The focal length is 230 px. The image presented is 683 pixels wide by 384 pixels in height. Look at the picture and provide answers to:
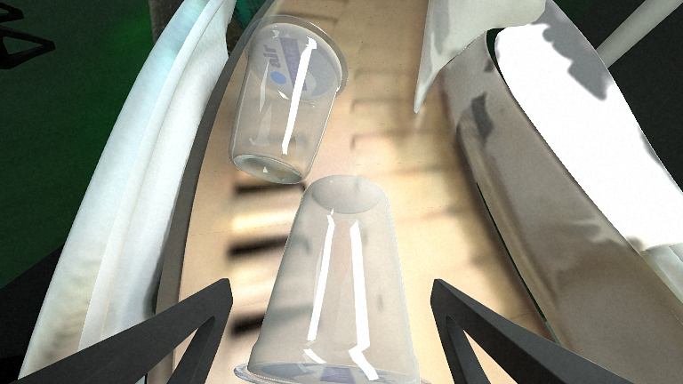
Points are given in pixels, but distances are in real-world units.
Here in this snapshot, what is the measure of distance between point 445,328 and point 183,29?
22.4cm

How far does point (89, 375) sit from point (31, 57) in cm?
66.1

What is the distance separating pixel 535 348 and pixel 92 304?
0.14 metres

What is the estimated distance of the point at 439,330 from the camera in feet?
0.32

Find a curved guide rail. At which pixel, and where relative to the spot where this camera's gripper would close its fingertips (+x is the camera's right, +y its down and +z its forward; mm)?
(54, 339), offset (-94, 6, -25)

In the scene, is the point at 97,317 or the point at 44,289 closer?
the point at 97,317

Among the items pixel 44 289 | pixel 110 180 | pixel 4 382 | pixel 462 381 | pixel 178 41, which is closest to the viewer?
pixel 462 381

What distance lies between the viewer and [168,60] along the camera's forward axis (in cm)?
14.0

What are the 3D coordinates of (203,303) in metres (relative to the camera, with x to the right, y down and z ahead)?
(-0.049, 0.039, 0.081)

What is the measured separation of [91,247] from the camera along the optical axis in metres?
0.09

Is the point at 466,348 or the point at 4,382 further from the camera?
the point at 4,382

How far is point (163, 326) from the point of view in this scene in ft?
0.21

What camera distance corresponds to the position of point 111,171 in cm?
10.6

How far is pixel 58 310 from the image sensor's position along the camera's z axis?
0.08 m

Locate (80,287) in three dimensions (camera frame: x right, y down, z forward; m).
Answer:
(-0.098, 0.036, 0.087)

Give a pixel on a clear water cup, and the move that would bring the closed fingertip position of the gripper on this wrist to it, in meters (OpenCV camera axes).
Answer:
(360, 286), offset (0.011, -0.010, -0.022)

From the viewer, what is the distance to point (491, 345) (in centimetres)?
6.6

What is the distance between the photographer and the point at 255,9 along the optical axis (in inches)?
27.47
